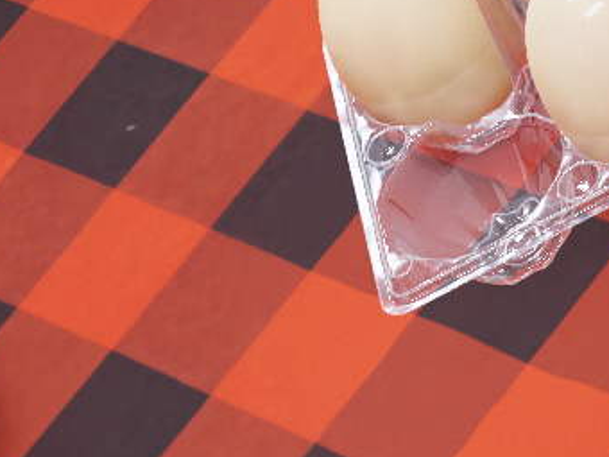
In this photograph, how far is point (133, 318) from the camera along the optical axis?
3.866ft

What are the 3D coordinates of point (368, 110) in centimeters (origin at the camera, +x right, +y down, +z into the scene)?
(1.5, -2.8, 113.3)

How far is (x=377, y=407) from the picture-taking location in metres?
1.113

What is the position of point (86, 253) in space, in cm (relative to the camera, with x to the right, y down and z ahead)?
(-5.5, 0.6, 120.4)

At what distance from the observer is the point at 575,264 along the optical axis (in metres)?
1.109

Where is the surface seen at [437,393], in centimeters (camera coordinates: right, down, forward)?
(3.1, 3.8, 110.5)

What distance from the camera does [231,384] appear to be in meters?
1.144

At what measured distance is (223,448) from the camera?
1.131 metres

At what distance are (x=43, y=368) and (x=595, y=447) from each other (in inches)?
6.89

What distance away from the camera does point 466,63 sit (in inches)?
43.96

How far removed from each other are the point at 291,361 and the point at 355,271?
2.8cm

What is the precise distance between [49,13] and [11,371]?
12.8 centimetres

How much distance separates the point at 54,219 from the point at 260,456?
124mm

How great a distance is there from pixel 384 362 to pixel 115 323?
8.9 cm

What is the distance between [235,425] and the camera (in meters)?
1.134

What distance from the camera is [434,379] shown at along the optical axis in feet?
3.638

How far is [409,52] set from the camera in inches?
43.76
